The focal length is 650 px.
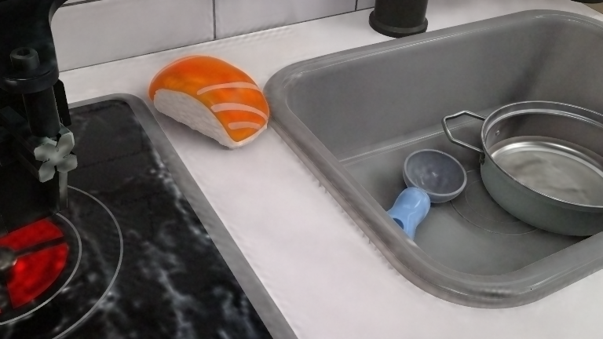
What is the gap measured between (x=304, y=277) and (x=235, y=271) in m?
0.026

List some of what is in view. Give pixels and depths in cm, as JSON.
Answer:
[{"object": "silver metal pot", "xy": [546, 187], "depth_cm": 39.3}, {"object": "orange salmon sushi toy", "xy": [191, 92], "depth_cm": 29.4}]

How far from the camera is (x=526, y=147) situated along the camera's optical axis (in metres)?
0.423

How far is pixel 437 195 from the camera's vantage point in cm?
36.0

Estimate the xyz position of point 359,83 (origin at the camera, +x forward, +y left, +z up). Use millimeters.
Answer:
(376, -33, 50)

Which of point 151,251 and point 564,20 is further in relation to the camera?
point 564,20

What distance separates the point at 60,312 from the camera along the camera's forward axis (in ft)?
0.726

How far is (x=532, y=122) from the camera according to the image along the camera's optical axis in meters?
0.417

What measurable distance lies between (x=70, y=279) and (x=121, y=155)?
0.237 ft

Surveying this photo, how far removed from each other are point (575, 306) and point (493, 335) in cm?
3.7

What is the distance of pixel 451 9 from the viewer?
0.432 metres

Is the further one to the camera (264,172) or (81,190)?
(264,172)

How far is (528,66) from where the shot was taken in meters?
0.442

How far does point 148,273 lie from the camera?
23.7 centimetres

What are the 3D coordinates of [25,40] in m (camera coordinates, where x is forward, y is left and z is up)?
(0.146, 0.062, 0.029)

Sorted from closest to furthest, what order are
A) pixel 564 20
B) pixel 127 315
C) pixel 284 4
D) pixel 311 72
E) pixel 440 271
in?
pixel 127 315
pixel 440 271
pixel 311 72
pixel 284 4
pixel 564 20

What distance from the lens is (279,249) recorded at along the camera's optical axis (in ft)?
0.837

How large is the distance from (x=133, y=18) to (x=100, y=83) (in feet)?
0.132
